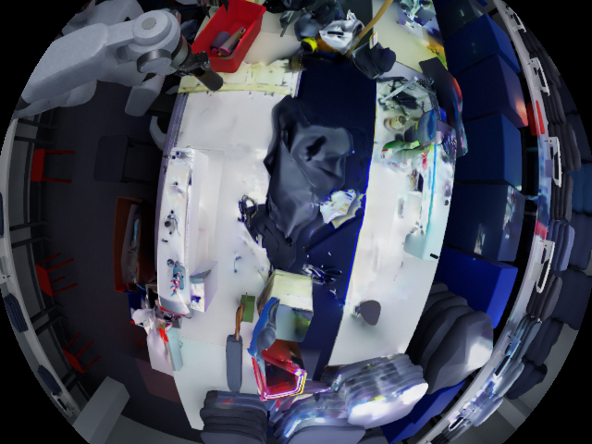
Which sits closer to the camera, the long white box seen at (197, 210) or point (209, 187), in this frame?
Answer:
the long white box seen at (197, 210)
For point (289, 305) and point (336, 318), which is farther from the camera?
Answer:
point (336, 318)
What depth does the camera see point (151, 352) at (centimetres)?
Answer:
78.0 cm
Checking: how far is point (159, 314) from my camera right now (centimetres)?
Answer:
75.7 cm
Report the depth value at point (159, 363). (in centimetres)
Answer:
78.0 cm
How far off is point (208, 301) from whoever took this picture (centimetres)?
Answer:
68.5 cm
